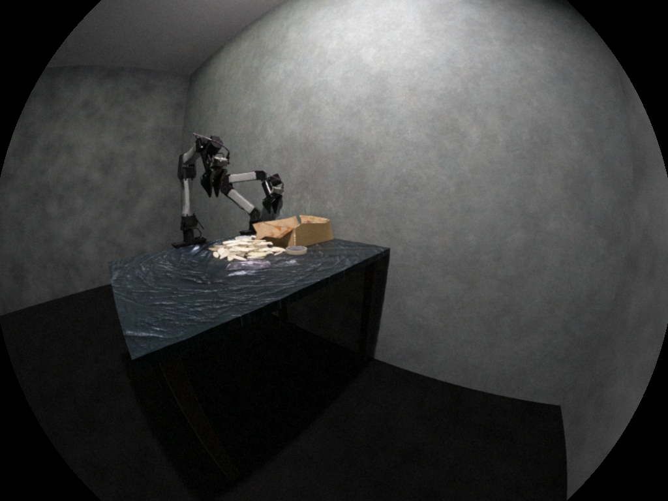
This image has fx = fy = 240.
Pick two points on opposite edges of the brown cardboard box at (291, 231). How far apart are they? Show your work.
Actual size ~ 41.8 cm
Edge pixels: (255, 236), (331, 227)
Apparent size = sqrt((331 - 255)**2 + (236 - 227)**2) = 77 px
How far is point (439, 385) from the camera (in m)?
1.088
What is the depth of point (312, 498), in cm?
50.2
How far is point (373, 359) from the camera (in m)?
1.352
